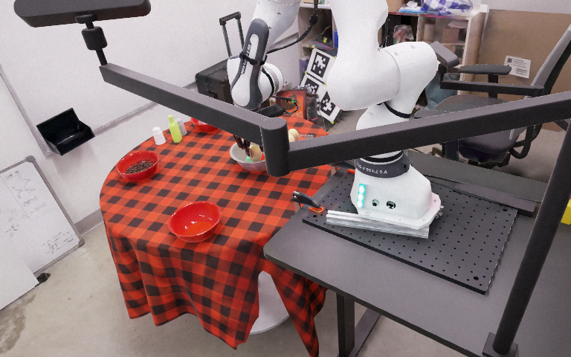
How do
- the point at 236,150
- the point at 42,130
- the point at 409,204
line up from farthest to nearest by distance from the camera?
the point at 42,130 → the point at 236,150 → the point at 409,204

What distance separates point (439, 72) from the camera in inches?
48.54

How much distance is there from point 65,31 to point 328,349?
6.517 feet

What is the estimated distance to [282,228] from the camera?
1.06 m

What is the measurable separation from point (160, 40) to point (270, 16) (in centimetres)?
168.7

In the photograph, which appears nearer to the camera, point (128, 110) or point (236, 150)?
point (236, 150)

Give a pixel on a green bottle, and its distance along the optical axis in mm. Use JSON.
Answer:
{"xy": [175, 132], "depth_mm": 1686}

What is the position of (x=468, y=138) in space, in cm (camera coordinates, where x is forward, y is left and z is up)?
(199.1, -91.3, 19.8)

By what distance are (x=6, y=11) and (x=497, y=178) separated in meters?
2.13

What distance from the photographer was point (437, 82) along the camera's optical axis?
2851mm

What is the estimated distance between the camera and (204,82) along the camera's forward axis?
2701 mm

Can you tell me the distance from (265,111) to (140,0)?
71.6 cm

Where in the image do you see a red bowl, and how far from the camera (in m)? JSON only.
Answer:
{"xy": [140, 155], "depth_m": 1.576}

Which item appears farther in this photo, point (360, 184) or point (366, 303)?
point (360, 184)

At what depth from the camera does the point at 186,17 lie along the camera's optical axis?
2.56m

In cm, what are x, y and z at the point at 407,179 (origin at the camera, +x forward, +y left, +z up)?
(94.3, -28.7, -0.3)

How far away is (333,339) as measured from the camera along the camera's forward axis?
170.9 cm

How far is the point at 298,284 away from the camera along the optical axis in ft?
4.28

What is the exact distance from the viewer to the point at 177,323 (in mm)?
1855
